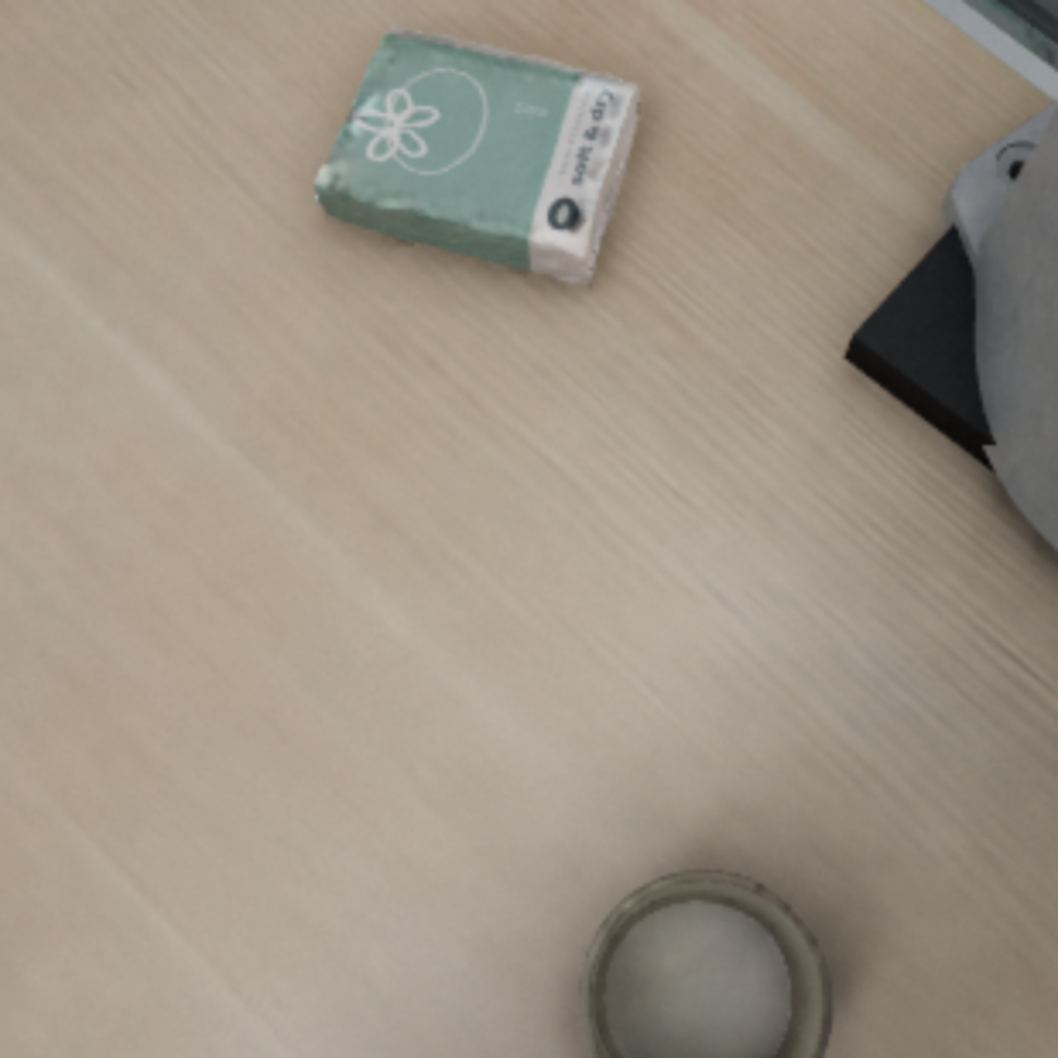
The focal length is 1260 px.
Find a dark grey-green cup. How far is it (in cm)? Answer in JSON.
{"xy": [665, 1011], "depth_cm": 30.8}
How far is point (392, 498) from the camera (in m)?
0.347
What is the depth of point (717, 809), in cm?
32.5
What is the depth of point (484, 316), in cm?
36.2
